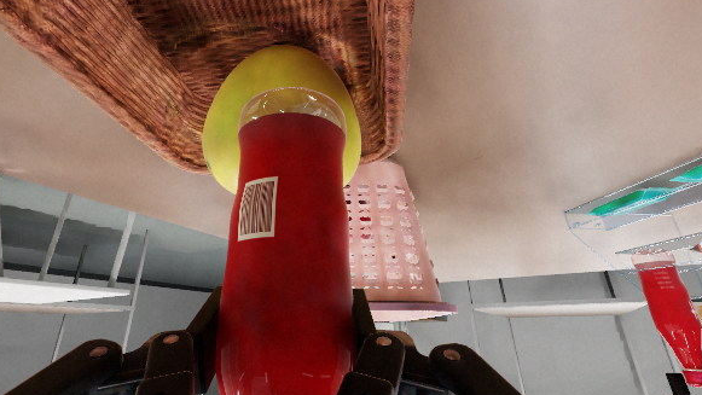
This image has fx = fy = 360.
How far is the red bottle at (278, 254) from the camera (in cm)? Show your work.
True size ~ 4.7 cm
Endpoints: (227, 254), (348, 254)
Size in pixels = 348 - 227 = 121 px
Distance from the camera = focal length * true size / size in pixels = 360 * 4.7 / 121 = 14.0 cm
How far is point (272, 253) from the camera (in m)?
0.125
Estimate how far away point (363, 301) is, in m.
0.138
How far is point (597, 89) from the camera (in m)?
0.317
